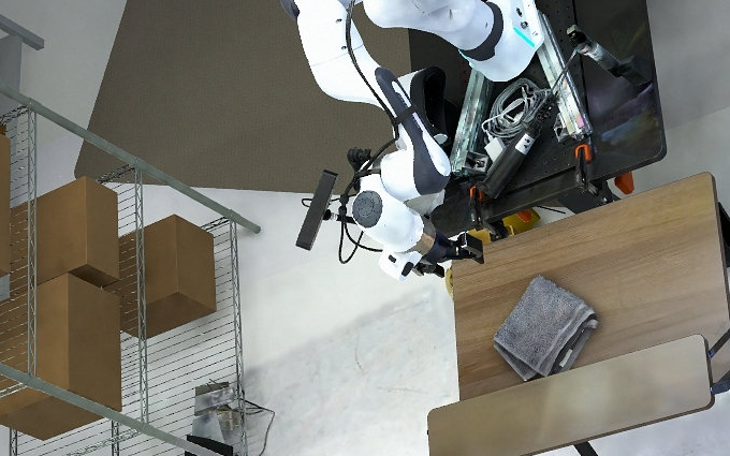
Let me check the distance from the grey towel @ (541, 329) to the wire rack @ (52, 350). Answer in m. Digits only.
1.43
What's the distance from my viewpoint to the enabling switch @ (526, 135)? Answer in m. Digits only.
4.41
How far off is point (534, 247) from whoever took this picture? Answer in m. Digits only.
4.38
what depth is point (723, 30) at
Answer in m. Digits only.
5.17
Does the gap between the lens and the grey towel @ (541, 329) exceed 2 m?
yep
